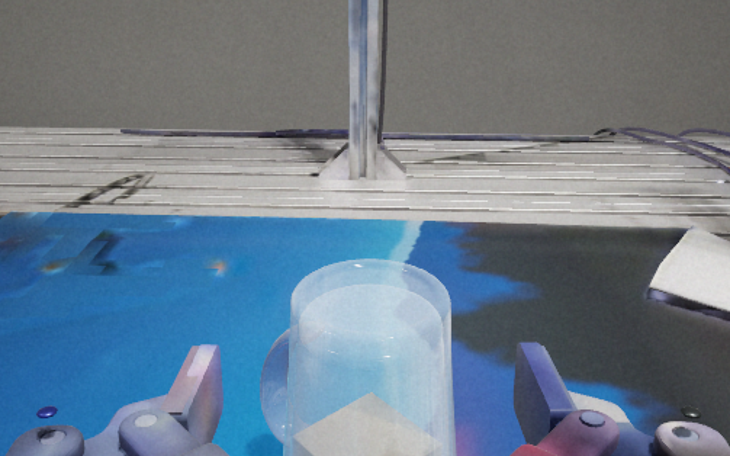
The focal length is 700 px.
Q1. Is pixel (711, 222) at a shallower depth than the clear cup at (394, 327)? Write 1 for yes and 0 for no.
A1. 0

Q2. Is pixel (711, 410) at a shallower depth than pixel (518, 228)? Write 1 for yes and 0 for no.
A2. 1

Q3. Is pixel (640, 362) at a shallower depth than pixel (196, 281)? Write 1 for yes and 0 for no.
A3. 1

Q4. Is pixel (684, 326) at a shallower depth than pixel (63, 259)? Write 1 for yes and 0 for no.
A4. 1

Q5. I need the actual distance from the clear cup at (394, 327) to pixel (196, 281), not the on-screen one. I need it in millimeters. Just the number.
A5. 326

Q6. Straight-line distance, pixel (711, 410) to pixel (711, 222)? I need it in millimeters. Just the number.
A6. 306

